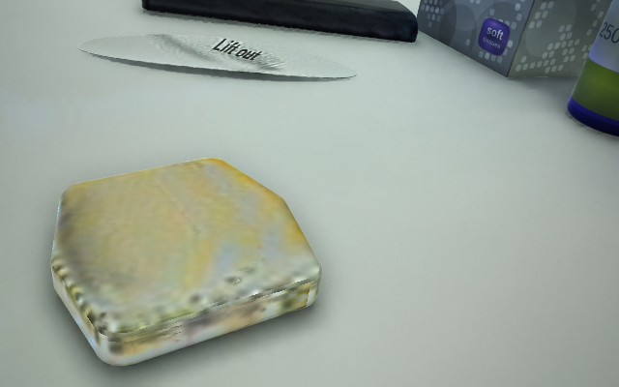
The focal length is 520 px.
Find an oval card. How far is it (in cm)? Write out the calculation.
Pixel: (270, 61)
Edge pixels: (86, 41), (347, 65)
Size in the image = sqrt((347 - 86)^2 + (65 - 41)^2) = 262 px
Actual size ≈ 15.3 cm
Depth = focal length * actual size / size in the image = 520 * 15.3 / 262 = 30.4 cm
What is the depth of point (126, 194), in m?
0.16
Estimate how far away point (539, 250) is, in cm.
18.5
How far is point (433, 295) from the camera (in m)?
0.16
